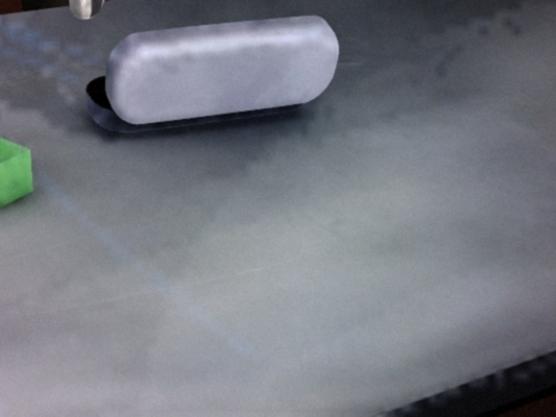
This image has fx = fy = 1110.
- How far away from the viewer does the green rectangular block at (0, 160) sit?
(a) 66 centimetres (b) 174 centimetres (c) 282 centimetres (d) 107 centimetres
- (a)
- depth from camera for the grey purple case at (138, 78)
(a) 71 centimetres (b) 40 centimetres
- (a)
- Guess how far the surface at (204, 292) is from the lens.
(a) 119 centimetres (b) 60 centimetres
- (b)
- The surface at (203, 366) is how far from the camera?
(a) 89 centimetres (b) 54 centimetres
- (b)
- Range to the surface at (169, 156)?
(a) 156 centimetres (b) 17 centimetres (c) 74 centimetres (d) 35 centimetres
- (c)
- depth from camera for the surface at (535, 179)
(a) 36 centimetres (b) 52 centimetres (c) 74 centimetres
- (c)
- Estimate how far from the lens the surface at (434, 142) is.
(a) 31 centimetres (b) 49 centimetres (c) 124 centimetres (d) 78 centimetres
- (d)
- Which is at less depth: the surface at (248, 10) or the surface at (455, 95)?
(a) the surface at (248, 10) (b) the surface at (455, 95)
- (b)
